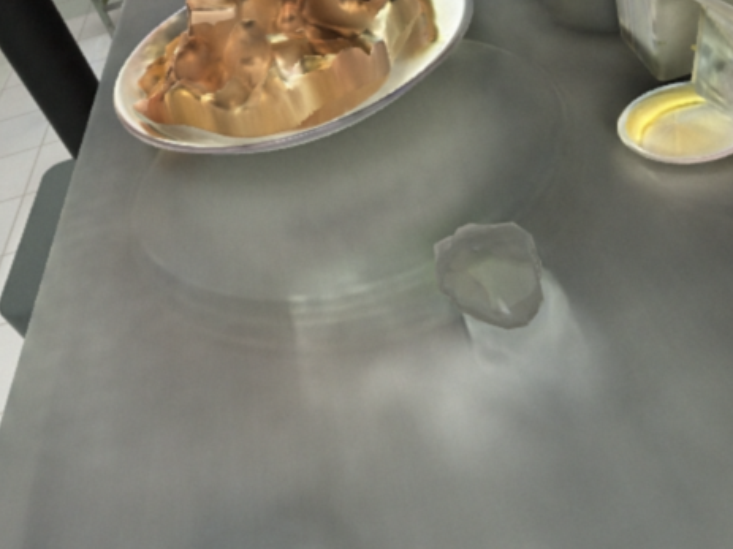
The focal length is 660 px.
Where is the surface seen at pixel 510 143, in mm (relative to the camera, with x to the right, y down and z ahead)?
(87, -79, 393)

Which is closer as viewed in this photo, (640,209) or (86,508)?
(86,508)

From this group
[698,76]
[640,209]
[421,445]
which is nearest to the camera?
[421,445]

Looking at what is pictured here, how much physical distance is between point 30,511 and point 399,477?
16.5 centimetres

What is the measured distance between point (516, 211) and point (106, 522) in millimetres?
246

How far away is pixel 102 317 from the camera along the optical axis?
37.1cm

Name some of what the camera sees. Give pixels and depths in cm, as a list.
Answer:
- chopped meat [338, 76]: 40.6 cm
- small dish [675, 125]: 36.0 cm

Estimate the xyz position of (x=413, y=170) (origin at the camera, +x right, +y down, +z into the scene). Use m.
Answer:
(0.029, -0.064, 0.397)

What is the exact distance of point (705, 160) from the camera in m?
0.329

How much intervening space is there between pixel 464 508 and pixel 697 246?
0.167m

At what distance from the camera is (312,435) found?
28.7 centimetres

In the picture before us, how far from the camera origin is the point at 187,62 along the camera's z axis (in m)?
0.441

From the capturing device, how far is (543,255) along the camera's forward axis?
0.327 meters

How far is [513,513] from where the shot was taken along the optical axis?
246mm

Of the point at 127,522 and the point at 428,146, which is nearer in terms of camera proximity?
the point at 127,522

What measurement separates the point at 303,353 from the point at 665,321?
0.539 feet

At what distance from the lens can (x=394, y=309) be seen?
32.5 cm

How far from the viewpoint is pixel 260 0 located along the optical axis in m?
0.440
